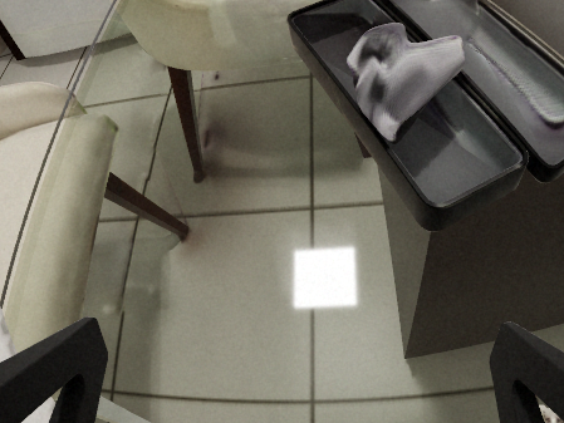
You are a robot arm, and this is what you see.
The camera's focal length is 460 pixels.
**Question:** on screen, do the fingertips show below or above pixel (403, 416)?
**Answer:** above

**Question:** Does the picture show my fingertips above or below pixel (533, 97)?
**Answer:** below

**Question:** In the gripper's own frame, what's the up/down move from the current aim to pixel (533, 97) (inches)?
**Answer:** up by 0.9

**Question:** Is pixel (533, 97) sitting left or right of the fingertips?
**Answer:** right

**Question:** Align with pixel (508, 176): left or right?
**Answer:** right

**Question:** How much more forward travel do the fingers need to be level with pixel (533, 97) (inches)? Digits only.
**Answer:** 6.3

